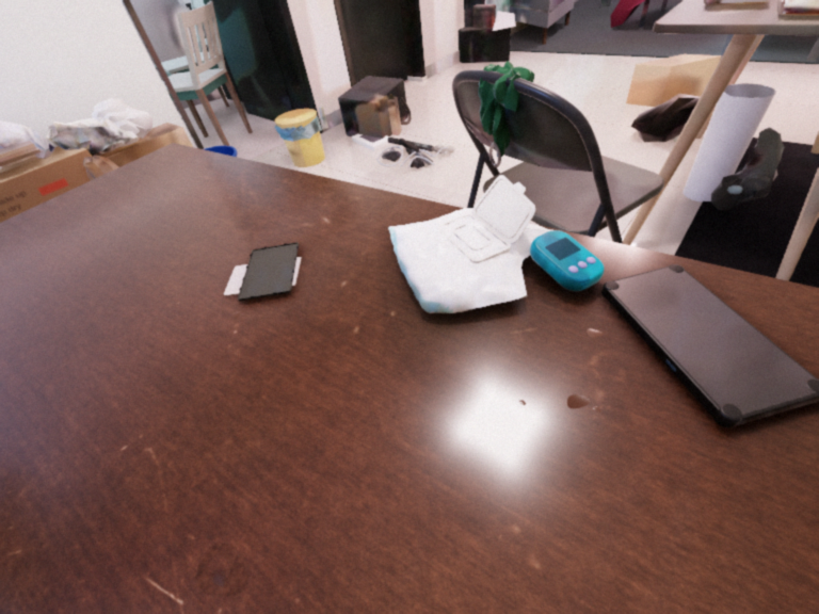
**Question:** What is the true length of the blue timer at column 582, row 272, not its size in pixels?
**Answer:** 2.9 inches.

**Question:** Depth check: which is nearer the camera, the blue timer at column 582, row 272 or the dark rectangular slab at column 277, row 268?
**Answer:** The blue timer.

